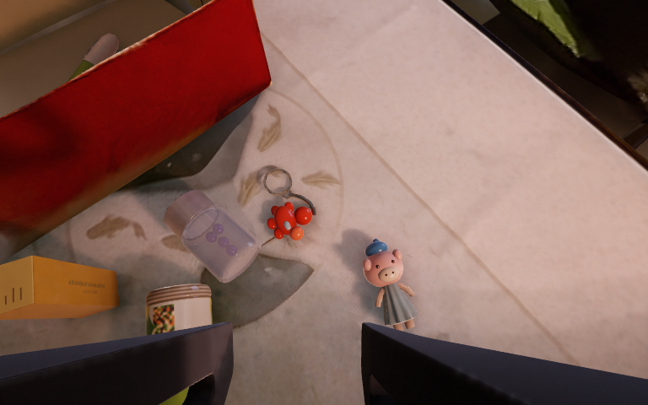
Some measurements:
Q: how far between the small yellow carton seen at [53, 284] and the red figure keychain seen at [284, 224]
A: around 15.0 centimetres
Q: Depth to point [369, 391], please.
A: around 7.2 centimetres
Q: What distance is the red figure keychain seen at [284, 224] from the camera at?
A: around 25.6 centimetres
Q: How far is the small yellow carton seen at [53, 284] from where the picture was taken?
A: around 19.4 centimetres
Q: Find the distance between point [196, 26] and the camera.
A: around 21.8 centimetres
